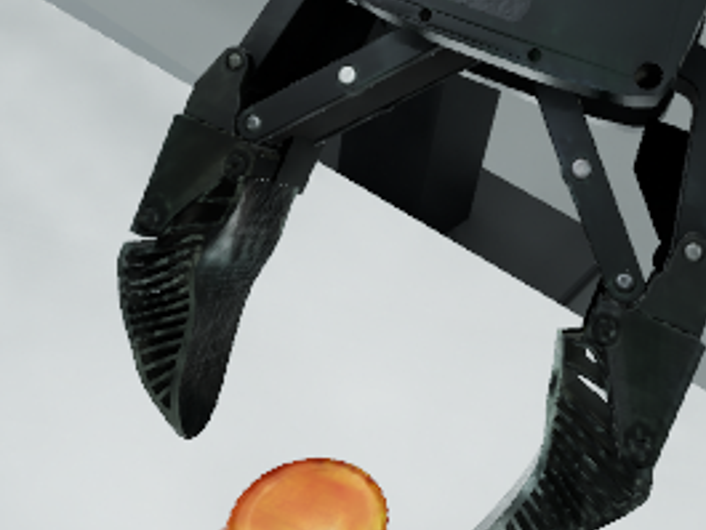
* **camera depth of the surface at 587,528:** 163 millimeters.
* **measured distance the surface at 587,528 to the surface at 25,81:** 524 millimeters.
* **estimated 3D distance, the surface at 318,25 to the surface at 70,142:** 367 millimeters.
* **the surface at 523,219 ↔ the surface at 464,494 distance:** 949 millimeters.
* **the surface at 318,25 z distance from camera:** 199 millimeters.
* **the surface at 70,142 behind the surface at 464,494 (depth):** 168 millimeters.
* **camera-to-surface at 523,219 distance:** 1260 millimeters.
